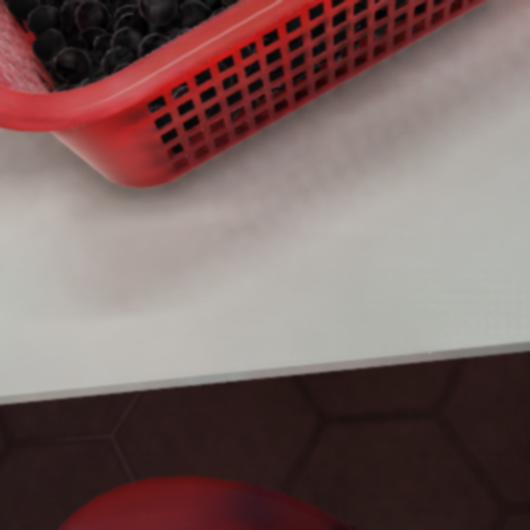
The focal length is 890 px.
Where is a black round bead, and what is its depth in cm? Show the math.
Position in the image: (96, 11)
Edges: (75, 15), (109, 15)
Size in pixels = 109 − 75 = 34 px
Physical size ≈ 1.7 cm
Distance = focal length × physical size ÷ size in pixels = 890 × 1.7 ÷ 34 = 44.5 cm
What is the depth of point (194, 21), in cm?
41.6
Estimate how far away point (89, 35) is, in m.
0.45
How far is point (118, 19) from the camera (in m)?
0.46
